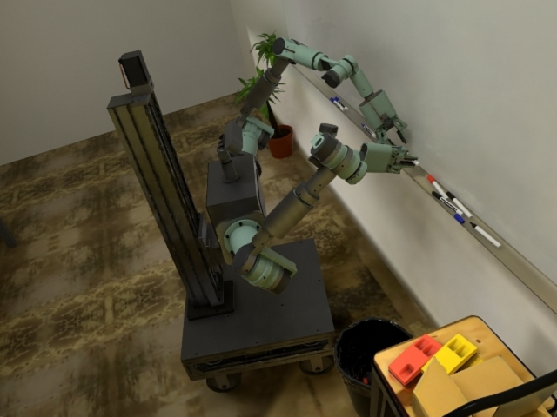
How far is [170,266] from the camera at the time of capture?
280.8 centimetres

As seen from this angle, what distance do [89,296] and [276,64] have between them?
1.719 meters

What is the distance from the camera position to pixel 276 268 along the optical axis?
1360 millimetres

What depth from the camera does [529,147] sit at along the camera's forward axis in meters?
1.146

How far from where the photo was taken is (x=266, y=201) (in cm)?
312.6

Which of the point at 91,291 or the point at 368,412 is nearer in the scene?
the point at 368,412

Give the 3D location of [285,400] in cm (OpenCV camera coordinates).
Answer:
(3.0, 78.7, 201.3)

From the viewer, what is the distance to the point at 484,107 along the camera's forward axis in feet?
4.131

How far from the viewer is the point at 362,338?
1906 mm

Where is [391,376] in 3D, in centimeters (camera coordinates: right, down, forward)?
(27.3, 40.7, 119.2)

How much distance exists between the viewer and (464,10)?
3.957ft

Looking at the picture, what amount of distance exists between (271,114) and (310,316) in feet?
5.321

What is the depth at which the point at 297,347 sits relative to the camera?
1910 millimetres

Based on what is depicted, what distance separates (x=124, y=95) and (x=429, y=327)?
1572 millimetres

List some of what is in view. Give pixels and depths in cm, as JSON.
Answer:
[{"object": "potted plant", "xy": [276, 142], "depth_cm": 341.2}, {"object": "red eraser", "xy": [406, 360], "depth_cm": 119.0}]

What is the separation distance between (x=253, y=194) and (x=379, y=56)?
0.676 meters

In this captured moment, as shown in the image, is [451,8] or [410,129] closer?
[451,8]

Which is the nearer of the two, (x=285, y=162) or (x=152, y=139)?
(x=152, y=139)
